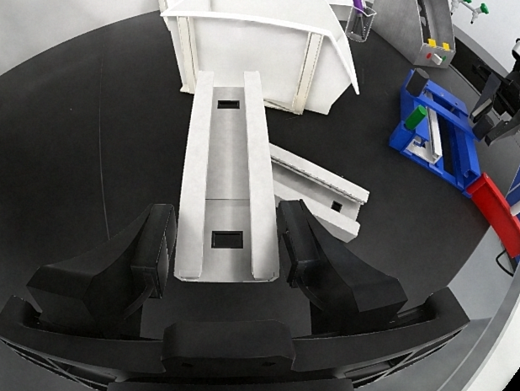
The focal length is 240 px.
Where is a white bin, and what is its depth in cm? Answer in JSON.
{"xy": [281, 34], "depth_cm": 20.9}
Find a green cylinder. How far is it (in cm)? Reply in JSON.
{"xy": [421, 115], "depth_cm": 19.7}
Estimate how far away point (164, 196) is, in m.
0.22
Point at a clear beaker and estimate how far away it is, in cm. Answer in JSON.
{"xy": [359, 20], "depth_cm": 36.5}
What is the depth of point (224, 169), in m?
0.15
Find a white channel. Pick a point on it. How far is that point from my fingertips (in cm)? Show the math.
Where the fingertips would meet: at (226, 215), depth ≈ 12.3 cm
White channel: at (236, 152), depth ≈ 15.7 cm
Ahead = object depth - fingertip depth = 15.7 - 12.3 = 3.4 cm
Right of the fingertips ≈ 0.6 cm
Down from the fingertips ≈ -3.5 cm
Distance = √(ahead² + right² + down²) = √(3.4² + 0.6² + (-3.5)²) = 4.9 cm
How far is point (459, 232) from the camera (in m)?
0.19
